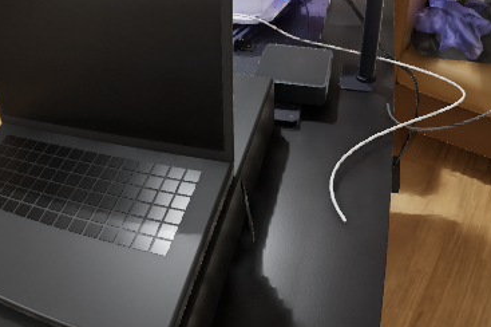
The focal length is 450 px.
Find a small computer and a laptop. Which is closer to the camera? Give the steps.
Small computer: at (295, 63), depth: about 73.5 cm
Laptop: at (127, 203), depth: about 43.5 cm
Comparison: 43.5 < 73.5
Closer: laptop
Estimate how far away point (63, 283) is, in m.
0.357
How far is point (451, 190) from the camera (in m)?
1.504
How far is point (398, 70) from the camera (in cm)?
148.3
